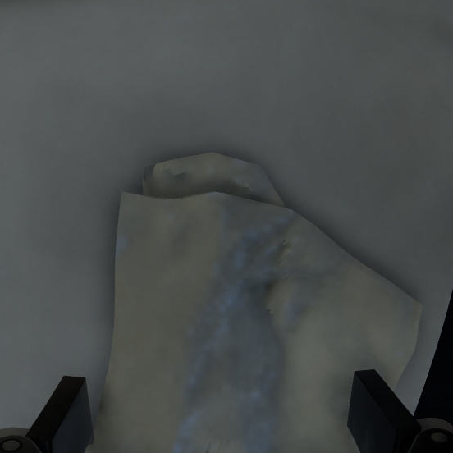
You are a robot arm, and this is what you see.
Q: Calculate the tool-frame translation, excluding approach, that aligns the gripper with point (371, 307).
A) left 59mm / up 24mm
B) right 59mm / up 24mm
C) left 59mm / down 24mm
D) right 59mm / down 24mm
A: B) right 59mm / up 24mm
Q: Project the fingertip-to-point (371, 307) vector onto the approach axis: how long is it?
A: 17mm.
